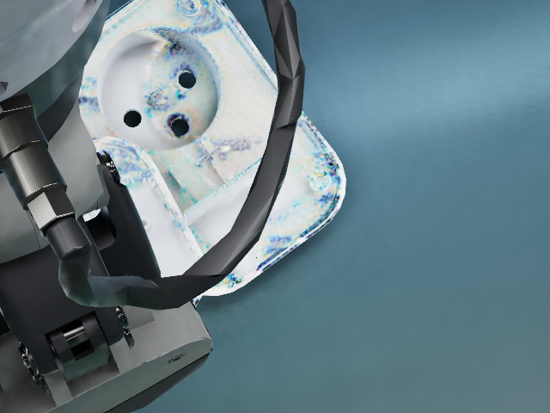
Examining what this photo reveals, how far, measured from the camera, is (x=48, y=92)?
1.596 ft

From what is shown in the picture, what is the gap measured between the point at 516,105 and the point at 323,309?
0.081m

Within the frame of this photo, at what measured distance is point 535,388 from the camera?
70.1cm

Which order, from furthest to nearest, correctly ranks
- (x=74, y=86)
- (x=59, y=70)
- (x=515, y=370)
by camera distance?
(x=515, y=370) → (x=74, y=86) → (x=59, y=70)

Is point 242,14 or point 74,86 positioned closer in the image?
point 74,86

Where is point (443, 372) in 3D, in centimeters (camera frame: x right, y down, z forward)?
(4.6, 4.5, 70.3)

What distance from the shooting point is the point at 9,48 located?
0.443 metres

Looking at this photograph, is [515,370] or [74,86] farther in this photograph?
[515,370]

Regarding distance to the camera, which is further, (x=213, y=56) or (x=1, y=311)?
(x=213, y=56)

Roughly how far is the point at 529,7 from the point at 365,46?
4.9cm

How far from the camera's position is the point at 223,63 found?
70.8cm

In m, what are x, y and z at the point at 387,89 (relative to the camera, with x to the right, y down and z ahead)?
(0.032, -0.033, 0.732)

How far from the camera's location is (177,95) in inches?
28.50

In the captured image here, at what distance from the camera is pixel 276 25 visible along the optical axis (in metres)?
0.542

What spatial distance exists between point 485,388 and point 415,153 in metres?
0.071

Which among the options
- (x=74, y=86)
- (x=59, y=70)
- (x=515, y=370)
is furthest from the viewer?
(x=515, y=370)

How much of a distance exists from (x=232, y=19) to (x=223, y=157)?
0.038 m

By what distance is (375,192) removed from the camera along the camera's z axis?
0.721 metres

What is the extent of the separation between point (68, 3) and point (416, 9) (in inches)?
11.67

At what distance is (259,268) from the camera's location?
700 millimetres

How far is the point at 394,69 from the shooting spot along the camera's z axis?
73.4 cm

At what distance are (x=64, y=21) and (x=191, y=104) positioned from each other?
0.266m

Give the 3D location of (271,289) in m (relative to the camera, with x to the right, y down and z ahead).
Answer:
(-0.001, 0.023, 0.712)
